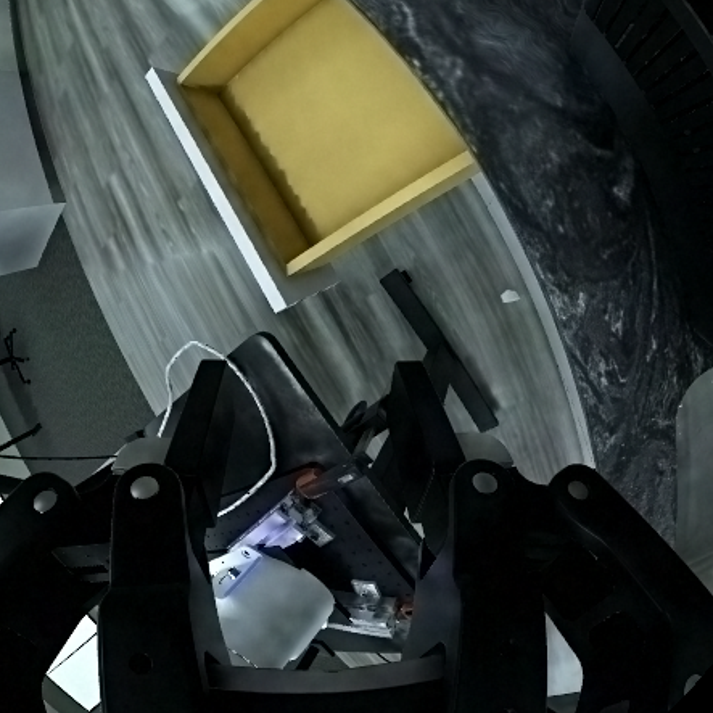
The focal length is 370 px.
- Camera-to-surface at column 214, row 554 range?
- The distance between the lens and the surface at column 214, row 554 is 18.7 in.
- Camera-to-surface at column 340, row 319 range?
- The distance between the lens and the surface at column 340, row 319 is 51.4 in.
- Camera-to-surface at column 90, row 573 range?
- The distance between the lens and the surface at column 90, row 573 is 1.8 in.
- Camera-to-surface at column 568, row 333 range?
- The distance between the lens and the surface at column 568, row 333 is 10.3 in.
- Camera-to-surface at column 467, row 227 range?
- The distance between the lens and the surface at column 467, row 227 is 41.3 in.
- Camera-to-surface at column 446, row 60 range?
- The distance between the lens and the surface at column 446, row 60 is 8.4 in.
